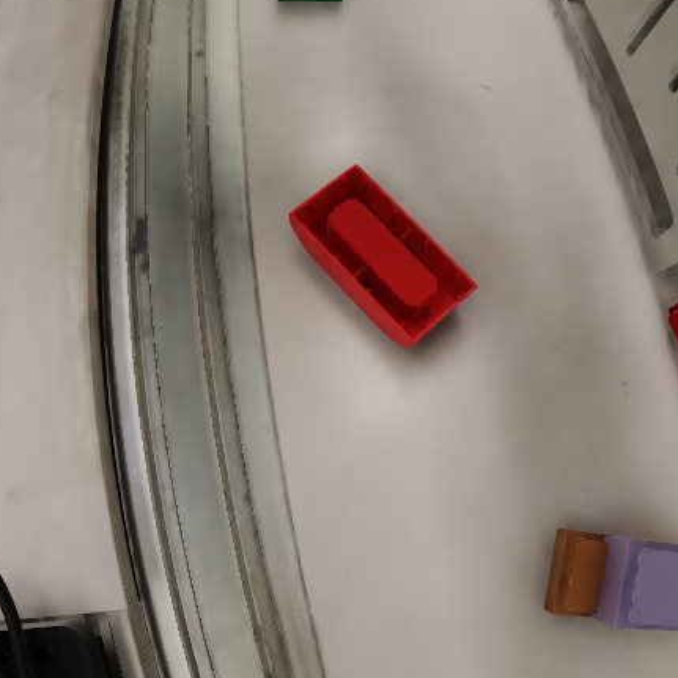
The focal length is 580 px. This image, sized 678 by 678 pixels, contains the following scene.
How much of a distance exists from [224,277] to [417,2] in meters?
0.168

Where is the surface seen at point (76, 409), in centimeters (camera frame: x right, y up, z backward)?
(-9.9, -2.4, -20.3)

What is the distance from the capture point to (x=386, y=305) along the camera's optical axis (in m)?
0.212

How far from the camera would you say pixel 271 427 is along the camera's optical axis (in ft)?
0.737

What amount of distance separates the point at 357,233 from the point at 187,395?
0.092m

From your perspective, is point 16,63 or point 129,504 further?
point 16,63

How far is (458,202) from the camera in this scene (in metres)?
0.231

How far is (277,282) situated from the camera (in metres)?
0.221

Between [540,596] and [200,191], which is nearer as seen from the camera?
[540,596]

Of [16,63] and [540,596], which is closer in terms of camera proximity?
[540,596]

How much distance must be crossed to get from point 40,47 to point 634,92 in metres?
0.282

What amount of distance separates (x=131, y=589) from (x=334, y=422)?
0.099 meters

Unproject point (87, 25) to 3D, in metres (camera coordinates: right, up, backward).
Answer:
(-0.131, 0.159, -0.250)

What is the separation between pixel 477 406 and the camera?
0.689 feet

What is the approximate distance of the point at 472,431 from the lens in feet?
0.681

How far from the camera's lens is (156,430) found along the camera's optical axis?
233 millimetres

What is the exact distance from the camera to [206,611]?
20.6 centimetres
